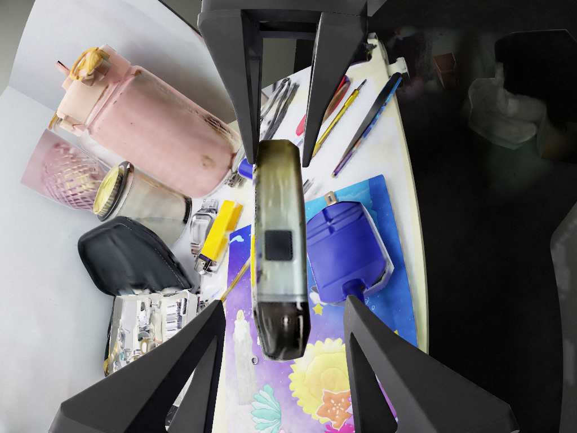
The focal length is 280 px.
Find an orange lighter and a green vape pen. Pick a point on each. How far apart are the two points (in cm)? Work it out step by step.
Orange lighter: pixel (202, 265), depth ≈ 26.7 cm
Green vape pen: pixel (275, 198), depth ≈ 13.8 cm
Gap across the image ≈ 9.6 cm
Depth gap = 26.7 - 13.8 = 12.9 cm
Distance = sqrt(gap across the image^2 + depth gap^2) = sqrt(9.6^2 + 12.9^2) = 16.1 cm
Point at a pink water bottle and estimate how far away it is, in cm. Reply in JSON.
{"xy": [195, 151], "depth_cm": 27.6}
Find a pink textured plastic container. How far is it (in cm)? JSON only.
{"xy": [73, 172], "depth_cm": 27.0}
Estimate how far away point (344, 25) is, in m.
0.095
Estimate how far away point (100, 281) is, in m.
0.335
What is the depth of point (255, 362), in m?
0.196
